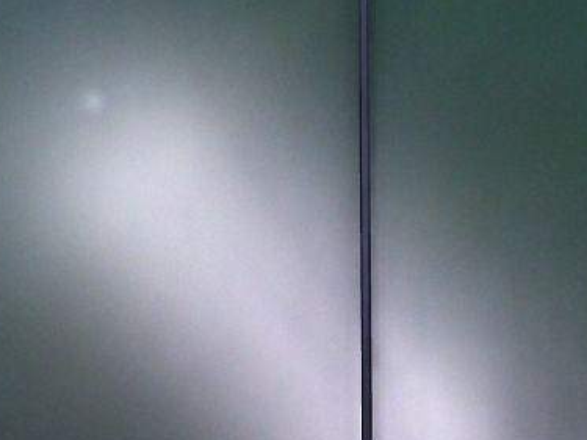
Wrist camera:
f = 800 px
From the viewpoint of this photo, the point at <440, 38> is 12.4 cm away.
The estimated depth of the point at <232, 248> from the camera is 12.5 cm.
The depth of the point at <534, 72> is 12.1 cm.
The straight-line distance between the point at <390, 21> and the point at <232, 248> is 4.3 cm.
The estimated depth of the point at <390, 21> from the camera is 12.5 cm.
